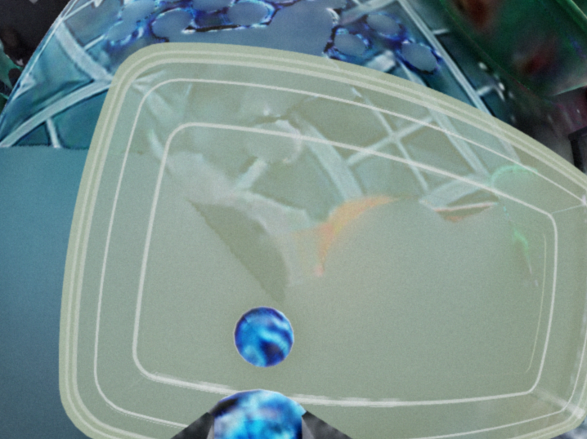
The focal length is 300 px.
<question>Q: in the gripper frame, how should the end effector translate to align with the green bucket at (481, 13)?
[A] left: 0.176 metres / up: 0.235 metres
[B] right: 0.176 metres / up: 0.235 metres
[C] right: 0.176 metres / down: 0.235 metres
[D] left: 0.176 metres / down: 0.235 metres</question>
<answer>B</answer>
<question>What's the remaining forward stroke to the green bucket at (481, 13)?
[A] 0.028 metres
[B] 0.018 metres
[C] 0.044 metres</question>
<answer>C</answer>
